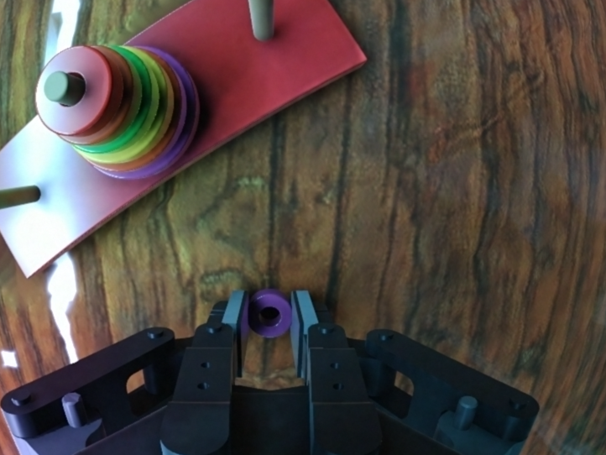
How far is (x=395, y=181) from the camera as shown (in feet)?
0.502

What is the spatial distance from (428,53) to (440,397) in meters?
0.139

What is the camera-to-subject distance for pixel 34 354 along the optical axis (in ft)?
0.497

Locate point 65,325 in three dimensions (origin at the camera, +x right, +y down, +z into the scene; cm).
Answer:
(-12.0, 5.0, 15.0)

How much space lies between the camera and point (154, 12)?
13.0 cm

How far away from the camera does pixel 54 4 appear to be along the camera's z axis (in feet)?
0.402

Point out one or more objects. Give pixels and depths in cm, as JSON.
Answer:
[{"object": "small purple ring", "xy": [253, 312], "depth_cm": 14.9}, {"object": "red disc", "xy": [88, 62], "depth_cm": 7.5}, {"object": "green disc", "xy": [146, 111], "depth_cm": 9.5}, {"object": "small orange disc", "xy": [122, 124], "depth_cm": 8.9}]

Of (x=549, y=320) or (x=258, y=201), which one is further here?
(x=549, y=320)

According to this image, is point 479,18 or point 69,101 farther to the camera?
point 479,18

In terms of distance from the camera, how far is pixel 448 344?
0.171 m

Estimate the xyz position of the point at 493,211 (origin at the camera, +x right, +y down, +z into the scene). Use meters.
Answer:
(0.094, -0.008, 0.161)

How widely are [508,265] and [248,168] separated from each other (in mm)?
138

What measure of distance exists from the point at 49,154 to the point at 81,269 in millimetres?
56

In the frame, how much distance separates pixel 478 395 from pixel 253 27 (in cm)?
13.4

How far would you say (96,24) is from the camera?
0.418 feet

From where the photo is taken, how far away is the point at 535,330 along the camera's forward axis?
0.579 ft

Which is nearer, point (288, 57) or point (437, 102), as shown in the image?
point (288, 57)

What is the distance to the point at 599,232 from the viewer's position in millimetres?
171
